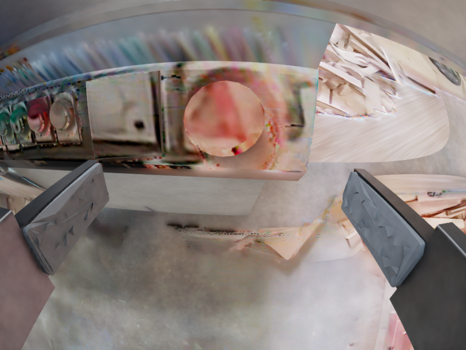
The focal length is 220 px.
<question>How far sideways must you move the gripper to be aligned with the push button @ (63, 120) (inches)? Number only. Positive means left.</question>
<answer>+5.7</answer>
<question>Where does the surface at (253, 103) sit laterally compared with the fingertips (inches)? Number only. Count left as positive.</question>
<answer>-0.6</answer>
<question>What is the projected distance from the fingertips to the push button @ (63, 120) along the approach direction (inches)? Number only.</question>
<answer>3.8</answer>
<question>Robot, is the emergency stop button @ (228, 110) under 7 in from your finger tips? Return a boolean.</question>
<answer>True</answer>
<question>How long is a straight line from the fingertips to the surface at (58, 119) (inches)? Number only.</question>
<answer>7.1</answer>
<question>Where do I need to move, side to side and up and down, to be pointing at the surface at (234, 114) (inches)? Number only. Count left and up as positive.</question>
<answer>(-0.1, +0.4)</answer>
